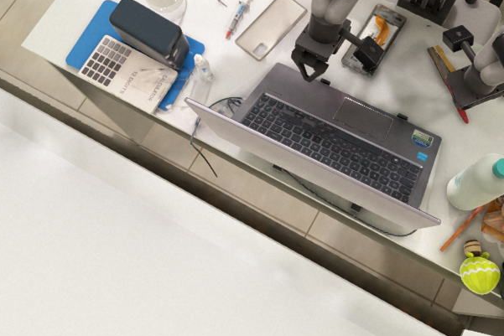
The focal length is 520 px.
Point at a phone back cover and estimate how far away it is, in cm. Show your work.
Position in the image: (272, 21)
Edges: (246, 52), (296, 0)
Apparent span = √((296 - 246)² + (52 - 0)²) = 72 px
Real span ≈ 15.5 cm
Distance from the camera = focal length · real span / apparent span = 520 · 15.5 / 72 = 111.9 cm
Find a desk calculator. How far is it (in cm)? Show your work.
Position in the image: (150, 78)
Edges: (91, 54), (165, 93)
Apparent span = √((165 - 91)² + (93 - 54)²) = 84 px
Real span ≈ 17.3 cm
Distance from the camera = focal length · real span / apparent span = 520 · 17.3 / 84 = 107.1 cm
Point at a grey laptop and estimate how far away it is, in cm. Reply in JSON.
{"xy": [324, 142], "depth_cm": 92.7}
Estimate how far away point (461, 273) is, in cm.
91.9
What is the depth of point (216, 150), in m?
1.249
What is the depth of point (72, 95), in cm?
181.6
